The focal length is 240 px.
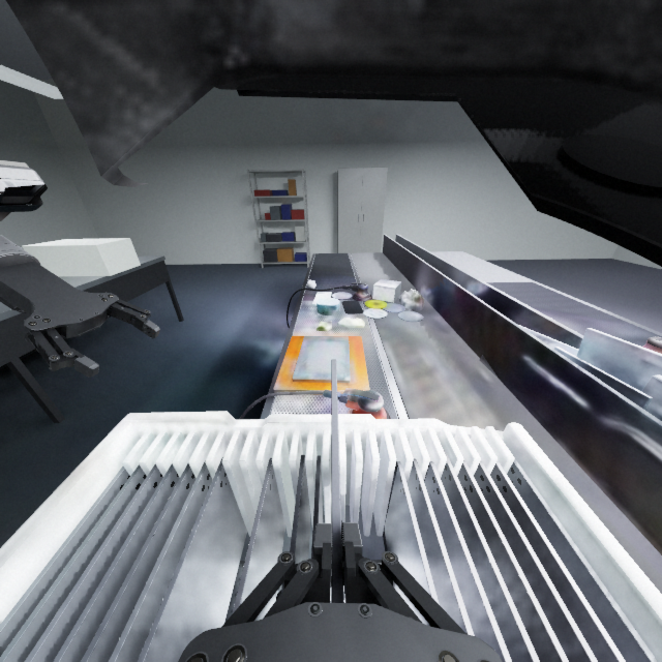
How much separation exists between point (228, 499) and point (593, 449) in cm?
72.9

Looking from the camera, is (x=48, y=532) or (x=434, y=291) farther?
(x=434, y=291)

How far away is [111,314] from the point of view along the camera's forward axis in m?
0.314

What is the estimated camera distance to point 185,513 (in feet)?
0.948

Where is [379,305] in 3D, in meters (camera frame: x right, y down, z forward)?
(0.267, -0.141, 1.348)

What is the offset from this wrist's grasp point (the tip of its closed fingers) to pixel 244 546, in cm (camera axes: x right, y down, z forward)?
(-15.2, 26.1, 28.4)

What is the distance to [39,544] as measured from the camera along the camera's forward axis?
0.246 m

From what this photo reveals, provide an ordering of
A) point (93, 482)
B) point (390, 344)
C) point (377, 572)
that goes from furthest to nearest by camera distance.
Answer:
point (390, 344) > point (93, 482) > point (377, 572)

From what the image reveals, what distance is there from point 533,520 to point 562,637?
0.281 feet

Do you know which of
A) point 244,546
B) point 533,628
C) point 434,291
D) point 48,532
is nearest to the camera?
point 533,628

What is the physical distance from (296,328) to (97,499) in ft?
2.904

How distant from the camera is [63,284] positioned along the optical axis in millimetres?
287

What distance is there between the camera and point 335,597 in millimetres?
109

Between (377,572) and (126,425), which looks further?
(126,425)

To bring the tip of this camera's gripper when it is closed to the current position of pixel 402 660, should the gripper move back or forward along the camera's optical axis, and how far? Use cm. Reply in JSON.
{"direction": "back", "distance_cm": 6.7}

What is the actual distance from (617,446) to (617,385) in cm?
11.8

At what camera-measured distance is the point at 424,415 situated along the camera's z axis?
0.683 m

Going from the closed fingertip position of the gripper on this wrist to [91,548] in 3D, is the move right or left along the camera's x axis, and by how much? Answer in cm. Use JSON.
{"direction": "left", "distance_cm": 26.6}

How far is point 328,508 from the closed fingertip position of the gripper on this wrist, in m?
0.301

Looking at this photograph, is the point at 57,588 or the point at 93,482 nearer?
the point at 57,588

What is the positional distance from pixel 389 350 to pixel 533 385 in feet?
1.477

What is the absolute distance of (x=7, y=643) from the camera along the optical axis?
0.701 feet

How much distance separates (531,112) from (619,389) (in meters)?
0.735

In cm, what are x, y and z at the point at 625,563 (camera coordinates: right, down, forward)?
(26.5, 20.9, 21.8)

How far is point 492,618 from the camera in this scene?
0.212m

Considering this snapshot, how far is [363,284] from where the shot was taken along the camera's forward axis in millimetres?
1429

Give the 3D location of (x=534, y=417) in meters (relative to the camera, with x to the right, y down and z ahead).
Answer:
(0.561, 0.238, 0.671)
